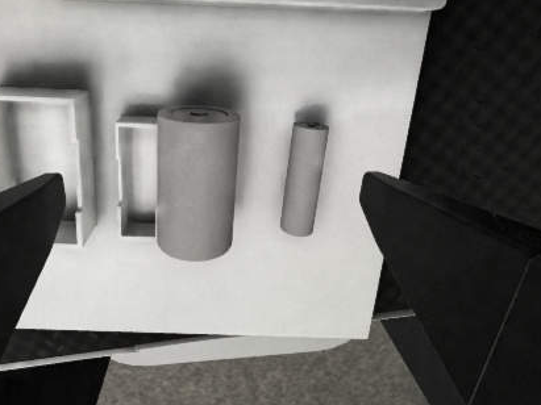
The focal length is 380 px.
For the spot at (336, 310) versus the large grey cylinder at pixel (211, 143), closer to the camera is the large grey cylinder at pixel (211, 143).
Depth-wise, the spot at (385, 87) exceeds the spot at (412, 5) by 1.0 inches.
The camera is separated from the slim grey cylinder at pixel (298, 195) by 6.6 inches.
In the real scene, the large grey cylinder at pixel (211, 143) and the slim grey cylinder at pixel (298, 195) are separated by 2.0 inches, point to point.
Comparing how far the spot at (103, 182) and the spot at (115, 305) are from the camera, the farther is the spot at (115, 305).
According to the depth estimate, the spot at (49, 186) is 3.5 inches from the camera.
